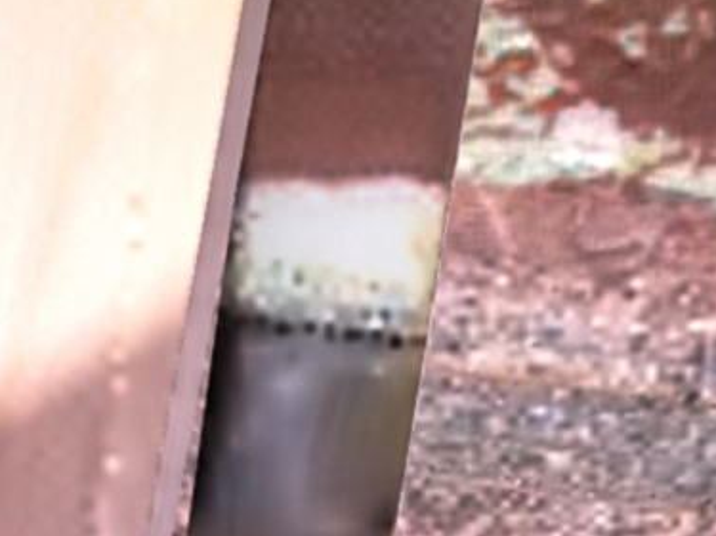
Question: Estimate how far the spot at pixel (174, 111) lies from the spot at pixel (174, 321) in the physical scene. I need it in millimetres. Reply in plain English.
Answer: Between the spot at pixel (174, 321) and the spot at pixel (174, 111), the distance is 22 millimetres.

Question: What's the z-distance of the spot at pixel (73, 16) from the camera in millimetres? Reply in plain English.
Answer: The range from the camera to the spot at pixel (73, 16) is 124 millimetres.

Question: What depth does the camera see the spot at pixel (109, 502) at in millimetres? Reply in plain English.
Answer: The depth of the spot at pixel (109, 502) is 128 millimetres.

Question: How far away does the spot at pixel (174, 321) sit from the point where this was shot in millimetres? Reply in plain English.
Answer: The camera sees the spot at pixel (174, 321) at a depth of 126 millimetres.

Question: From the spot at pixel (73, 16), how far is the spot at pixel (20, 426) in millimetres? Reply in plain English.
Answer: The real-world distance between the spot at pixel (73, 16) and the spot at pixel (20, 426) is approximately 44 millimetres.

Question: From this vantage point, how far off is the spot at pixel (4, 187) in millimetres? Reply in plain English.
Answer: The camera sees the spot at pixel (4, 187) at a depth of 126 millimetres.

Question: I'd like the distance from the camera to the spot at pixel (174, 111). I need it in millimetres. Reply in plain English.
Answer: The spot at pixel (174, 111) has a depth from the camera of 124 millimetres.

